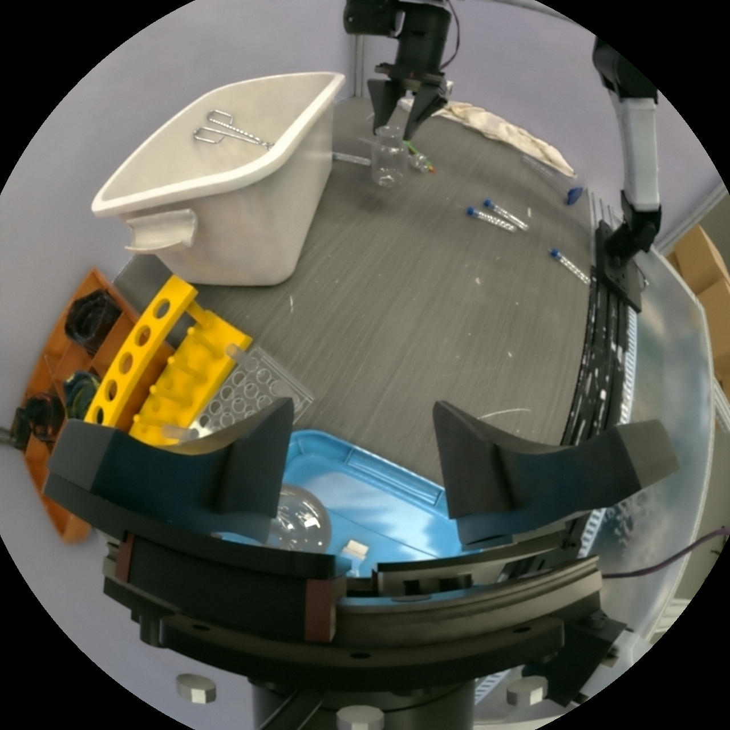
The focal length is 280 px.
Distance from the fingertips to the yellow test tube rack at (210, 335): 9.3 in.
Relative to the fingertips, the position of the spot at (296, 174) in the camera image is higher.
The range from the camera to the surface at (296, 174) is 9.1 in.
